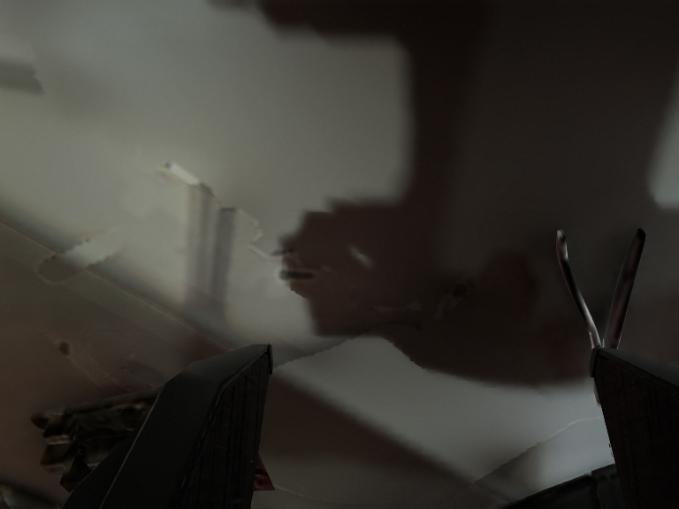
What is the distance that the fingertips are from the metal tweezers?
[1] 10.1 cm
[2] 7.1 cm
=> [2]
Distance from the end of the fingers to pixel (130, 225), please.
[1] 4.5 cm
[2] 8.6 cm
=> [2]
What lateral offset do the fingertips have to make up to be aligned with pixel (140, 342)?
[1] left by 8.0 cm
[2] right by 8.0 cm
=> [1]
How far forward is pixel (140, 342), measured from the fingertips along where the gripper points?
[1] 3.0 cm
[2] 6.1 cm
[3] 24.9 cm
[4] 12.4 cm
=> [2]
